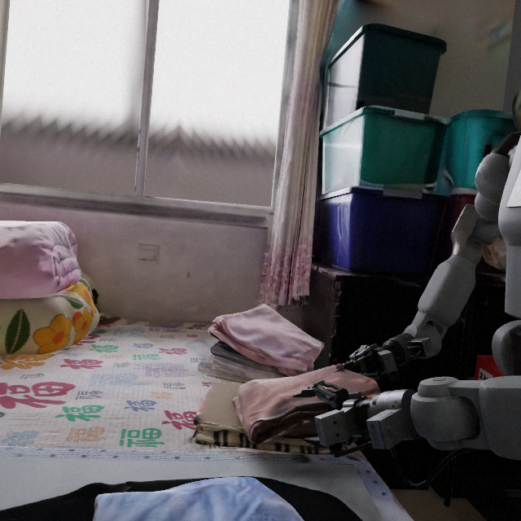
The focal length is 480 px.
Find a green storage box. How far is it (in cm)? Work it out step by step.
Location: (380, 141)
Edges: (386, 106), (386, 188)
Span in pixels = 188 - 106 = 82 px
Physical span ≈ 27.2 cm
Depth = focal length × physical span / span in pixels = 480 × 27.2 / 82 = 159.2 cm
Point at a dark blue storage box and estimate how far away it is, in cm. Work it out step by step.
Location: (400, 248)
Edges: (375, 274), (385, 188)
Span in pixels = √((385 - 375)² + (274 - 188)²) = 87 px
Physical span ≈ 30.1 cm
Depth = focal length × physical span / span in pixels = 480 × 30.1 / 87 = 166.1 cm
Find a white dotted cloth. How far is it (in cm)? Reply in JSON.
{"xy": [378, 487], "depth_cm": 87.0}
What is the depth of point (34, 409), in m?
1.087
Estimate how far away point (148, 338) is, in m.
1.880
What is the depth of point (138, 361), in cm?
152.4
